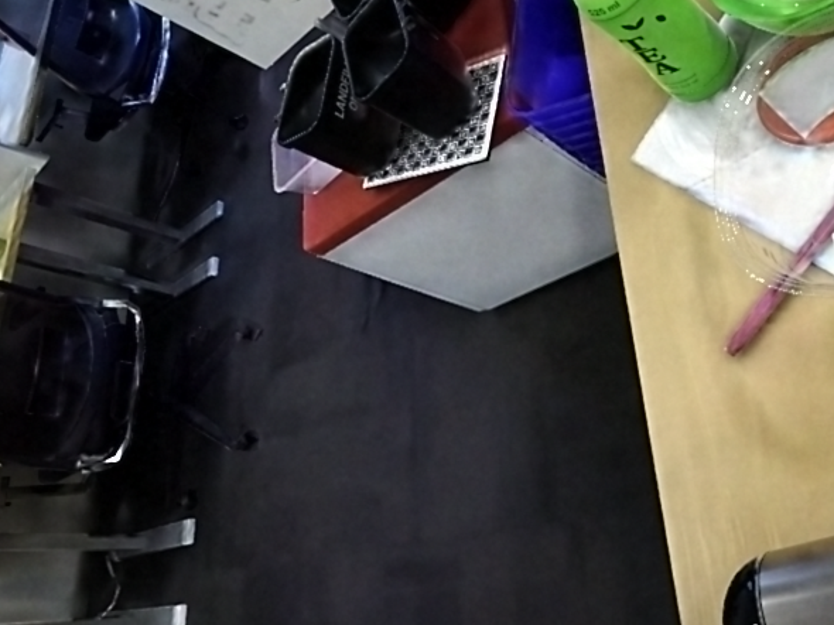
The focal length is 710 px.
Q: Can the hand, opened 20 centimetres, get around the black bin at pixel <380, 48>?
Options: Yes | No
A: No
Q: Distance of the calibration board at pixel <404, 167> from the lens?
Options: 758.1 centimetres | 220.5 centimetres | 408.8 centimetres | 118.9 centimetres
A: 118.9 centimetres
